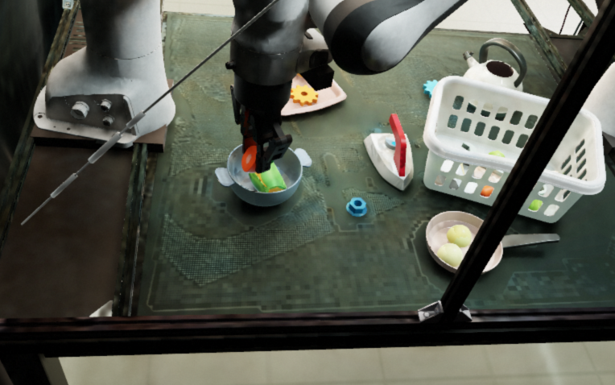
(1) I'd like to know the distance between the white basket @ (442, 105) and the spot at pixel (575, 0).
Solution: 71.2 centimeters
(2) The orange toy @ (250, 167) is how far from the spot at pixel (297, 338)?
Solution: 24.9 centimeters
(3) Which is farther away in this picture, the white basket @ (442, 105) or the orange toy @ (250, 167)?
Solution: the white basket
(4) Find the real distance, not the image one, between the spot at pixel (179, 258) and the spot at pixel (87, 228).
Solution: 14.2 centimeters
